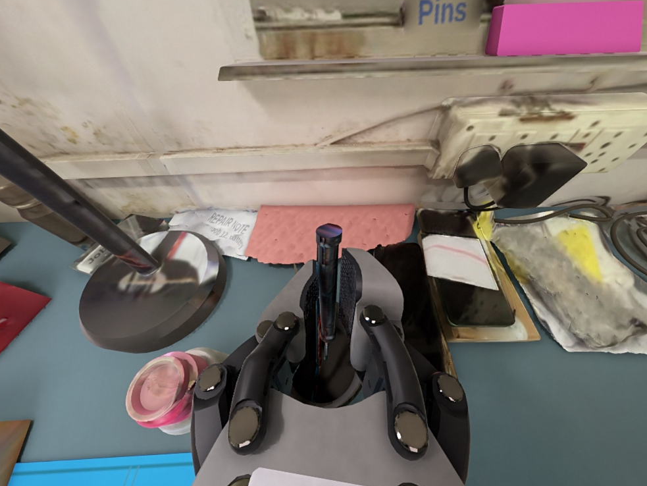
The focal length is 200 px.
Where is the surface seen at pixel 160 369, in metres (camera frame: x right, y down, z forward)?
(-0.116, 0.090, 0.142)

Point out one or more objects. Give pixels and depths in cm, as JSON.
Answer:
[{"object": "crumpled grey packet", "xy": [561, 259], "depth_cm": 29.2}, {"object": "pink rectangular block", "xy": [511, 21], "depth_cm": 17.1}, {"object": "black screwdriver", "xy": [327, 257], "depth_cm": 11.5}]

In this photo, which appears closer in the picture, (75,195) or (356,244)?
(75,195)

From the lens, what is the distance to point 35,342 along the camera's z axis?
0.835 ft

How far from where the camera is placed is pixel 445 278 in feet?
0.831

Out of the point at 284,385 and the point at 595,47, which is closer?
the point at 284,385

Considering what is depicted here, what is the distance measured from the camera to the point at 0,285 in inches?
9.56

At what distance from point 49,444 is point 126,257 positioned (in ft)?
0.639

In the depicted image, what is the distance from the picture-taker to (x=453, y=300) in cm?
24.0

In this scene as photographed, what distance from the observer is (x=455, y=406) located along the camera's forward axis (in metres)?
0.067

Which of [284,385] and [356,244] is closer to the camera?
[284,385]

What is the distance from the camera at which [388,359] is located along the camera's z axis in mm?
64

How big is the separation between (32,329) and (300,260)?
0.365 m

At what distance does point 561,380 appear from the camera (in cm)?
22.4

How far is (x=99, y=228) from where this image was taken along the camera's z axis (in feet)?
0.641

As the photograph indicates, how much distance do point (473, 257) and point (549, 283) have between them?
0.103m

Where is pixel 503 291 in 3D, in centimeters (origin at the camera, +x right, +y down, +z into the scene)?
(21.7, 5.9, 24.8)

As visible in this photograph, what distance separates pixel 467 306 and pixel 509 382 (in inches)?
3.45
